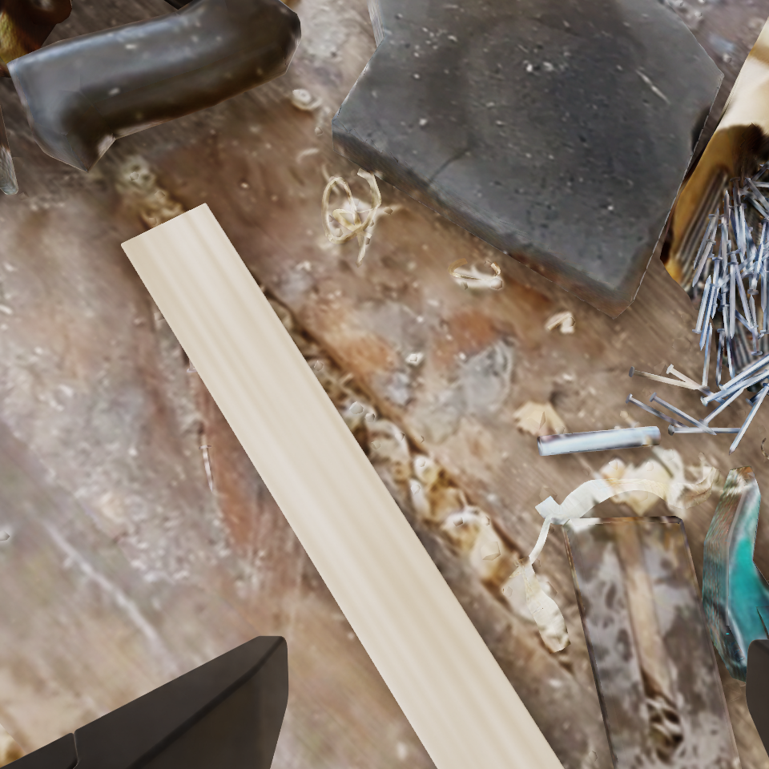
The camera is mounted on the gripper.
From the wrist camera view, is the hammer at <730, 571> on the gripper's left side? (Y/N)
N
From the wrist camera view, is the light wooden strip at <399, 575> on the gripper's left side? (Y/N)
Y
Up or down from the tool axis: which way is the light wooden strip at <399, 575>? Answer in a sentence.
It's down in the gripper's frame.
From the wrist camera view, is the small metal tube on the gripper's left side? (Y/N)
N
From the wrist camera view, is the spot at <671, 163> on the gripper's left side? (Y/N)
N
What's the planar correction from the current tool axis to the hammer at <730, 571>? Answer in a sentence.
The alignment correction needed for the hammer at <730, 571> in the gripper frame is 3.5 inches right and 1.7 inches down.
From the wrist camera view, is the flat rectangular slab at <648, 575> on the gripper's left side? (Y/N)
N
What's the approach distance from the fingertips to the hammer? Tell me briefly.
Approx. 5.7 inches.
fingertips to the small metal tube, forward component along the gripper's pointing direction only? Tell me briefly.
6.5 inches in the pointing direction.
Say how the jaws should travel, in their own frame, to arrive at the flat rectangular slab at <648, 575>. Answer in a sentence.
The gripper should go 2.4 inches right, 1.8 inches down and 5.9 inches forward.
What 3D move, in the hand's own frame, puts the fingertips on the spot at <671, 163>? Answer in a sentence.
Measured from the fingertips in the tool frame, the spot at <671, 163> lies 3.0 inches right, 4.4 inches up and 7.6 inches forward.
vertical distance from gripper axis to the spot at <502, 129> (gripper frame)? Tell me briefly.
Estimate: 4.8 inches up.
